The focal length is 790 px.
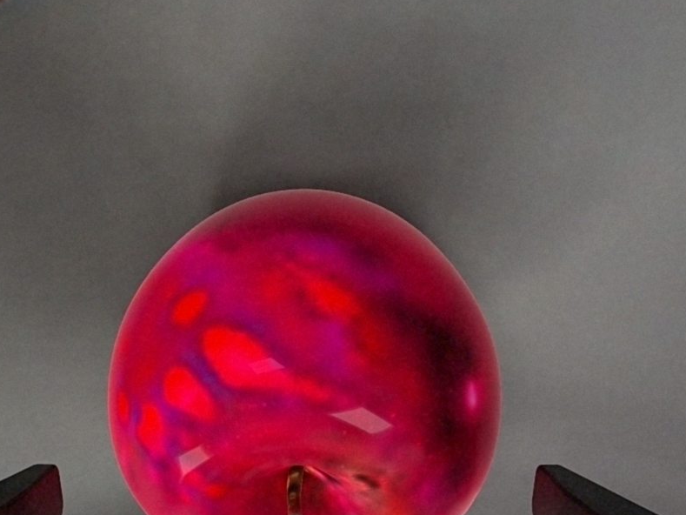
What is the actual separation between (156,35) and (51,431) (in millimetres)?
134

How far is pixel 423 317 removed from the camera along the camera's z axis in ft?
0.462

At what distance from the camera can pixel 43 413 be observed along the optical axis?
233mm

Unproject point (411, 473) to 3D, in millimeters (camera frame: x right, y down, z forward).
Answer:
(12, 38, 139)

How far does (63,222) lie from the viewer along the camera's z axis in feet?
0.629

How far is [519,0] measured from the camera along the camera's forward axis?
160 millimetres

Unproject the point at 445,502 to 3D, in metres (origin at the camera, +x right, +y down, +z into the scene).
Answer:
(0.019, 0.045, 0.147)

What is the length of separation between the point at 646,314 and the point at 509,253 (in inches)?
1.69

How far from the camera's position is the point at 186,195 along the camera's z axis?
0.187m

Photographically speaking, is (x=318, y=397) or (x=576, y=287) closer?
(x=318, y=397)

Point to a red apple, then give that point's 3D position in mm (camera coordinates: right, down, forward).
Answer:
(290, 362), at (-9, 17, 131)

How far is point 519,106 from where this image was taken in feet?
0.571

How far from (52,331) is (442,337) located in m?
0.121

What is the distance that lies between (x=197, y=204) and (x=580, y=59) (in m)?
0.092

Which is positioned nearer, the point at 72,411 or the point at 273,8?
the point at 273,8

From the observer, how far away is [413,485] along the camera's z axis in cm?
14.1

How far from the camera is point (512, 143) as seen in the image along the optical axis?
0.180 meters
